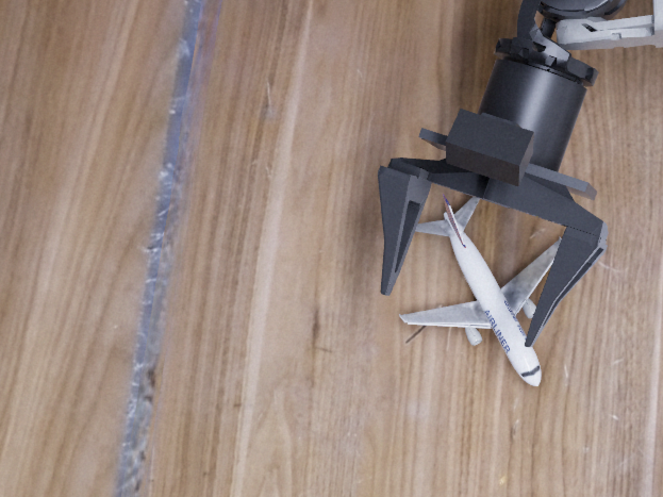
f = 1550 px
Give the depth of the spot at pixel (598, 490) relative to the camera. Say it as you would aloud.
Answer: one thousand fifty-eight millimetres
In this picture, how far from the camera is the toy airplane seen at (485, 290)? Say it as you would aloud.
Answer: one thousand ninety-five millimetres
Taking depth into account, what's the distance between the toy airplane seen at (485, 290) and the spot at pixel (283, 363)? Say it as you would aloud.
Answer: one hundred fifty-four millimetres
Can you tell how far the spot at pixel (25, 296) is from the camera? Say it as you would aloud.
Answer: one thousand one hundred fifty-nine millimetres
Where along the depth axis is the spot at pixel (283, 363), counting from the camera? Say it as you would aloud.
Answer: one thousand one hundred seventeen millimetres
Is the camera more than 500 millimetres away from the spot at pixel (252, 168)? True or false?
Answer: true
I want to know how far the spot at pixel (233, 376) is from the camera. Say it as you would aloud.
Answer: one thousand one hundred seventeen millimetres
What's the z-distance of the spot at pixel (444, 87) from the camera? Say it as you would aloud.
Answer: one thousand one hundred eighty-five millimetres
